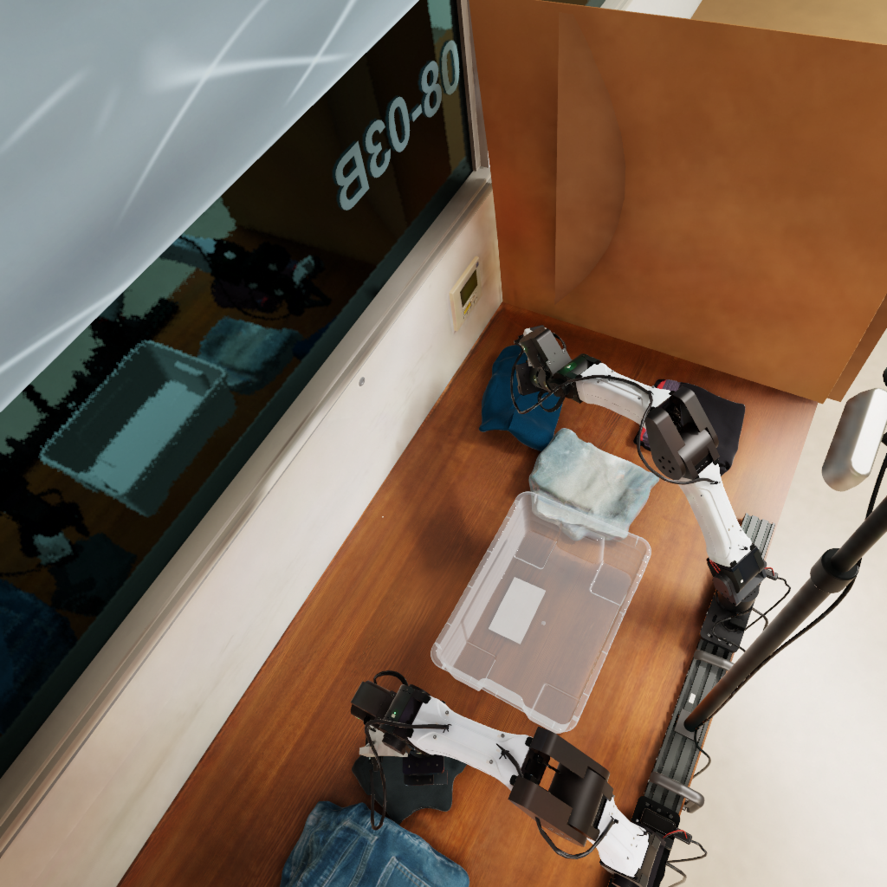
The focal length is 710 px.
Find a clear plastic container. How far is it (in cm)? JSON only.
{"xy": [549, 599], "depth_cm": 141.6}
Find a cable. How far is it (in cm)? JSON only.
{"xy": [760, 666], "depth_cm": 89.4}
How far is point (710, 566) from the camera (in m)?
1.274
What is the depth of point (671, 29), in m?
1.127
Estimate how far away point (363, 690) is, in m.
1.067
